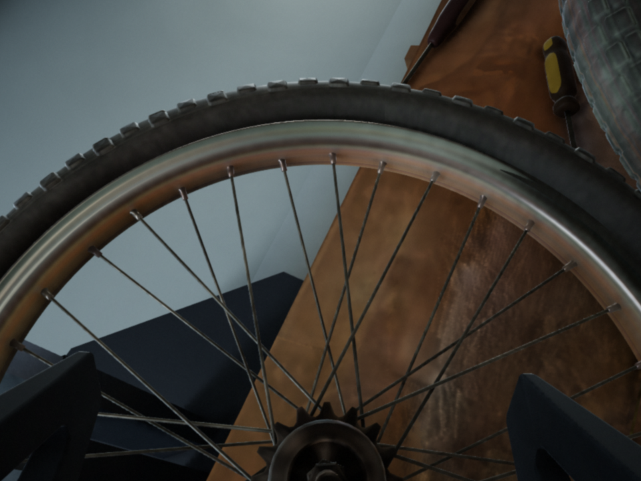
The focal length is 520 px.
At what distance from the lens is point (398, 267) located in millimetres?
423

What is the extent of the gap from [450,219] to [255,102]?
0.19m

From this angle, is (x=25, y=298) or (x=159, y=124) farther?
(x=159, y=124)

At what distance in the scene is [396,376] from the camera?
37.9 cm

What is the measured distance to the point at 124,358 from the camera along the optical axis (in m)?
1.04

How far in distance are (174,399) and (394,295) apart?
685 millimetres

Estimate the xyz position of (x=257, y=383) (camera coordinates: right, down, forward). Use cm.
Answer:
(-4.9, 11.2, 40.8)

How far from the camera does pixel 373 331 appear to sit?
40.2 cm

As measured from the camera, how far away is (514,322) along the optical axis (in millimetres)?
373

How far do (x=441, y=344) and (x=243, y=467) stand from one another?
16.9cm

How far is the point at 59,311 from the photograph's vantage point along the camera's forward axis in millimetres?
1485

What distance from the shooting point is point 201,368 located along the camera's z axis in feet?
3.20

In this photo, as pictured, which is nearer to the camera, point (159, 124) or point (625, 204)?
point (625, 204)

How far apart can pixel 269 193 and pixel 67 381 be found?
1.39 m

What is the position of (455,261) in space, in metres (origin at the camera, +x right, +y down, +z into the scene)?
(0.085, 0.013, 0.330)

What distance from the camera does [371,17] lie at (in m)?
1.72

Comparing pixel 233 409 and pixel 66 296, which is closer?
pixel 233 409
